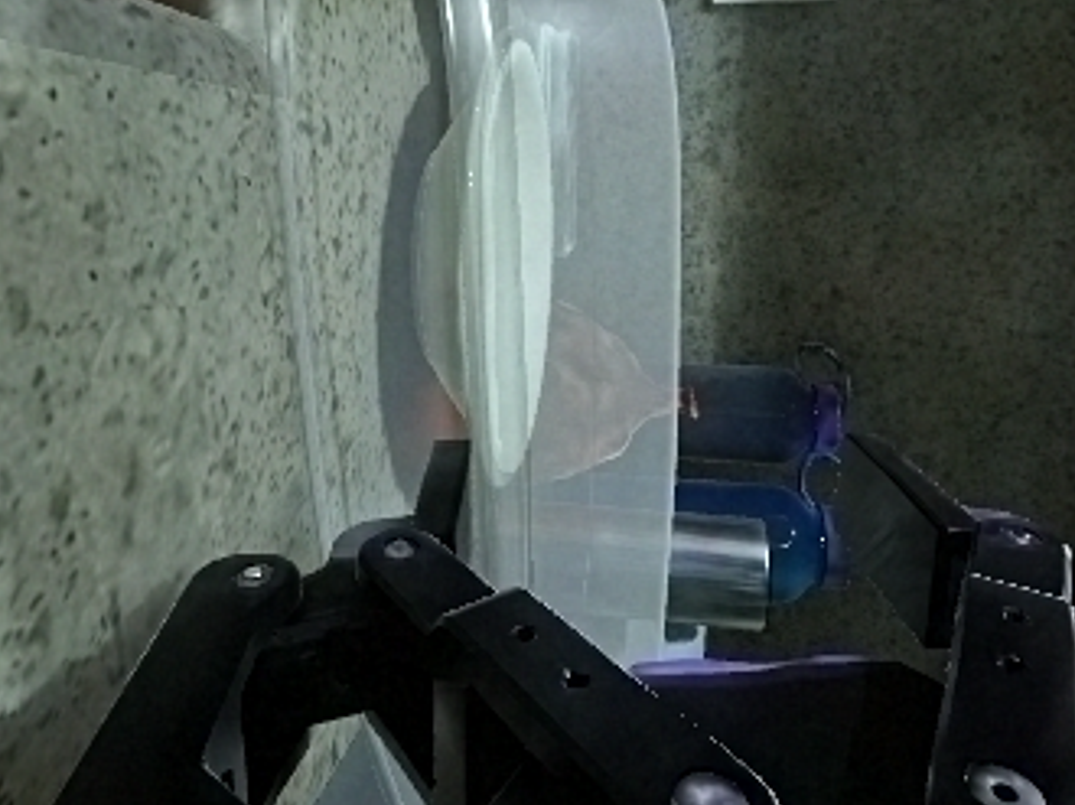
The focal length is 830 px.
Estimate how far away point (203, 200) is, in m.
0.200
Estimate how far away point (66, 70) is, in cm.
15.3
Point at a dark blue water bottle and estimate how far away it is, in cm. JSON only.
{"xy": [750, 399], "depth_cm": 74.5}
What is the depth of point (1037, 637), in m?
0.089
